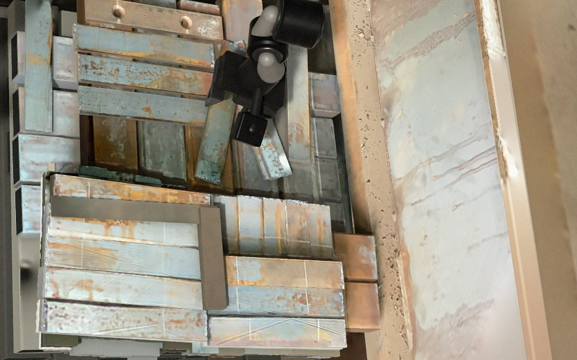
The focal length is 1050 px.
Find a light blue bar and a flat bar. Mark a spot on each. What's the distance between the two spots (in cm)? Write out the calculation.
Light blue bar: at (155, 43), depth ≈ 160.9 cm
Flat bar: at (296, 146), depth ≈ 169.6 cm
Gap in the image plane ≈ 26.6 cm
Depth gap = 169.6 - 160.9 = 8.7 cm
Straight-line distance = √(gap in the image plane² + depth gap²) = √(26.6² + 8.7²) = 28.0 cm
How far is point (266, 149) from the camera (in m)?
1.654
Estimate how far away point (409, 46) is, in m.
1.750
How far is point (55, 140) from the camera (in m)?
1.525
